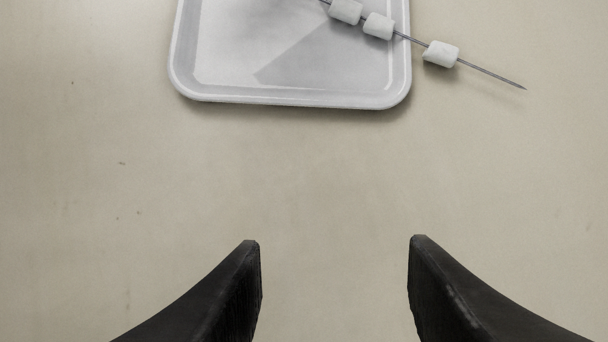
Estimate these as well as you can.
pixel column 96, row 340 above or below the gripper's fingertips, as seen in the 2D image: below
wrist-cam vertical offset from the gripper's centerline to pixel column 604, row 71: up 4.1 cm
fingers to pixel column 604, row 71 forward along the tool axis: 21.7 cm
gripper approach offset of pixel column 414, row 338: 9.3 cm
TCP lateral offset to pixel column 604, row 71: right 25.1 cm
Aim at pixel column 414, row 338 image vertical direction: down
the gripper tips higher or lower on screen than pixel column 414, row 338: higher
